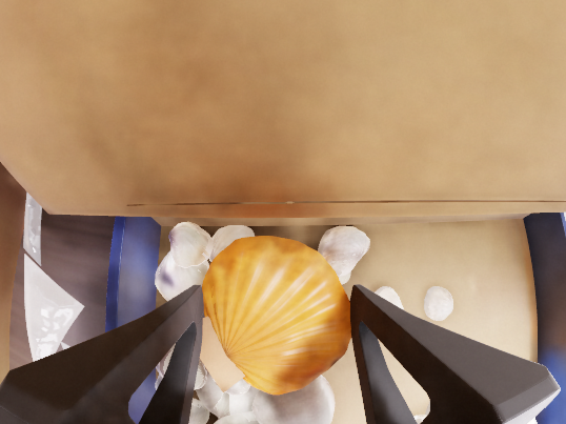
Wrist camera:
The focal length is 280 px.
For this image, determine the depth of the small white seashell seen at (433, 299). Answer in inches. Answer: 5.1 in
Need depth of the orange seashell seen at (298, 314) from the camera. Answer in inches. Answer: 3.8 in
Report the depth value at the shiny plastic sheet seen at (42, 308). Answer in inches. Answer: 4.3 in
How far is the small white seashell seen at (433, 299) located from pixel (326, 152)? Answer in inches. Answer: 4.5 in
